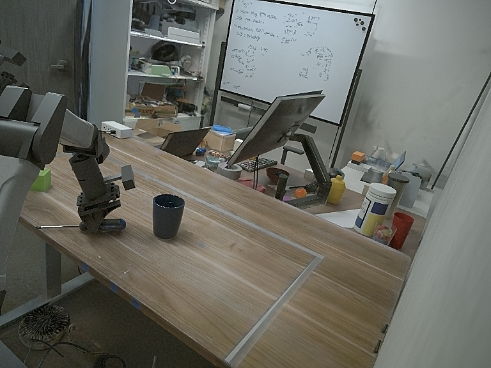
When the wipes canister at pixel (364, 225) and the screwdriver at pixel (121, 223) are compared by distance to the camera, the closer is the screwdriver.
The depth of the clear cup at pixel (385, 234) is four feet.
